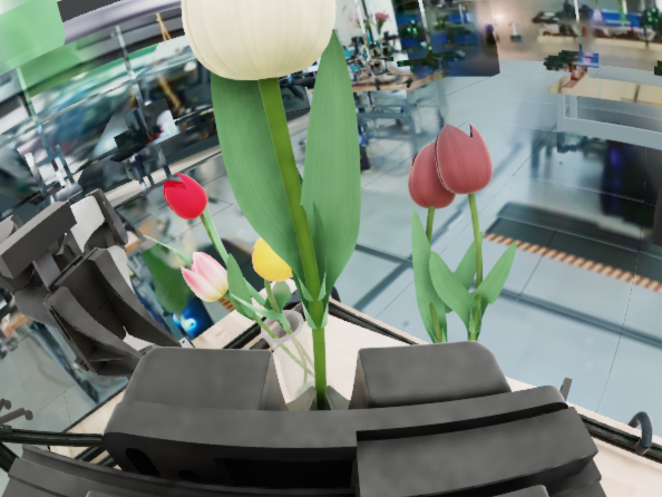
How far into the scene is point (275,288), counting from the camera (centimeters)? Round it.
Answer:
The estimated depth of point (275,288) from the camera is 29 cm.
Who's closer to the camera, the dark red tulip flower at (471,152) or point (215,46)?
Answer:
Between the dark red tulip flower at (471,152) and point (215,46), the one more in the foreground is point (215,46).
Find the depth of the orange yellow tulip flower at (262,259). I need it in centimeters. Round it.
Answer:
The distance from the camera to the orange yellow tulip flower at (262,259) is 22 cm.
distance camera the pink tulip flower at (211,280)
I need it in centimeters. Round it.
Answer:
The pink tulip flower at (211,280) appears at a camera distance of 30 cm.
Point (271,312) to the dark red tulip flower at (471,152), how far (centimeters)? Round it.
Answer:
Measured in 3D, the distance from point (271,312) to the dark red tulip flower at (471,152) is 21 cm.
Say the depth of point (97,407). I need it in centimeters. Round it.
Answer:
Seen from the camera, point (97,407) lies at a depth of 67 cm.
